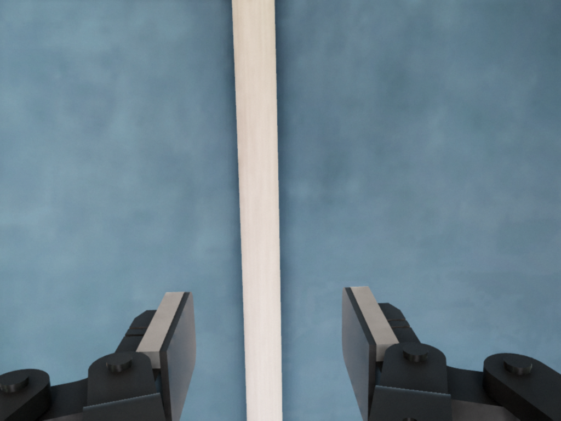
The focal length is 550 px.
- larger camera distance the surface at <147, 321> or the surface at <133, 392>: The surface at <147, 321>.
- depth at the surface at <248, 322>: 214 millimeters.
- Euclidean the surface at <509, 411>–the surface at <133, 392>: 69 millimeters.
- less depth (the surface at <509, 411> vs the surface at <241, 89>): The surface at <509, 411>.
